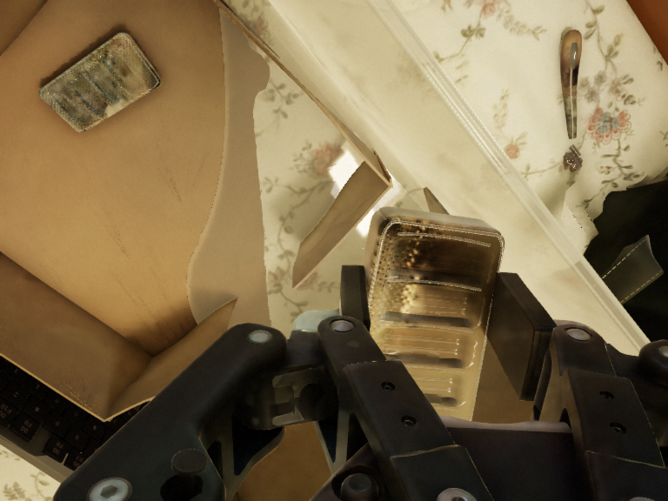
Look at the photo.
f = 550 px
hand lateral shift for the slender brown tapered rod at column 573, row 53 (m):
0.168 to the right
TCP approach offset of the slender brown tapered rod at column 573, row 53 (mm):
319
